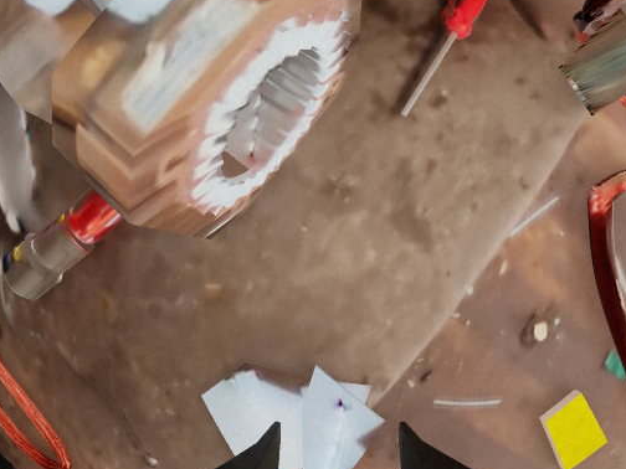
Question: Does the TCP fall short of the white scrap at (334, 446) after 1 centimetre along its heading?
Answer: Yep

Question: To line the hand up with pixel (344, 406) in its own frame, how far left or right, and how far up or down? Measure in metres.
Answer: Right by 0.003 metres, then up by 0.011 metres

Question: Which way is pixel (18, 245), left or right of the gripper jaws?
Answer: Left

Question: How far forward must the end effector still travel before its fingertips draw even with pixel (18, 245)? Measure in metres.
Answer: 0.008 metres

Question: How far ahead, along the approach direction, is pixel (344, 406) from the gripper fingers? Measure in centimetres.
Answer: 3.3 centimetres

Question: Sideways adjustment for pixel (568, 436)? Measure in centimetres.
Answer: Right by 15.2 centimetres

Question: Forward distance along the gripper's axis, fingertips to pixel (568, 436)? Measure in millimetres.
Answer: 27 millimetres

